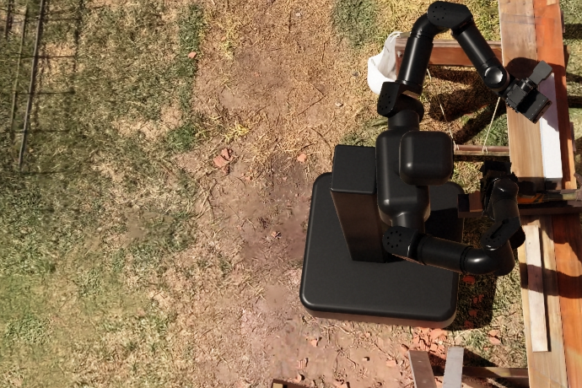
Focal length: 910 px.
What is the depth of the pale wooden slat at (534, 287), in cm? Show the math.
True size ≈ 43.7 cm
Opposite edges: (530, 225), (540, 352)
Apparent size = √((540 − 530)² + (352 − 225)²) = 127 px
Distance = focal length × true size ÷ apparent size = 910 × 43.7 ÷ 127 = 313.1 cm
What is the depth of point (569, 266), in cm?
310.0
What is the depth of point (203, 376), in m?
3.764
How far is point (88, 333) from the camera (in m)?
3.844
